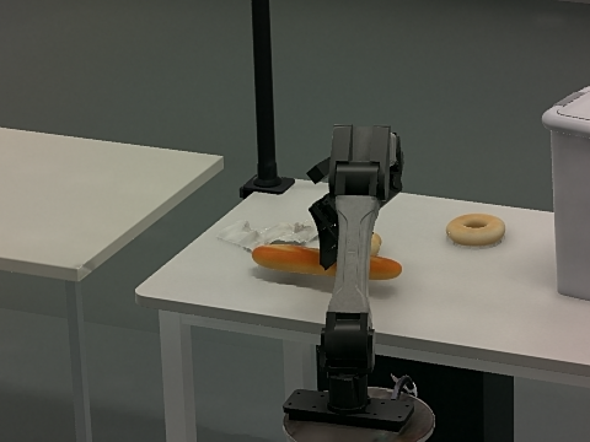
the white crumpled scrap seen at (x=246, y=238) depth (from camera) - 4.69 meters
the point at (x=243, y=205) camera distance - 4.87 meters
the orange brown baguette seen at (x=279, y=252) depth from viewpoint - 4.51 meters
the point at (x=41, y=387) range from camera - 5.91 meters
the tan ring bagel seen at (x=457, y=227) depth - 4.66 meters
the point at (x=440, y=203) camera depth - 4.85 meters
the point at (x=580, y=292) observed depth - 4.41 meters
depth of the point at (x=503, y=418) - 5.10 meters
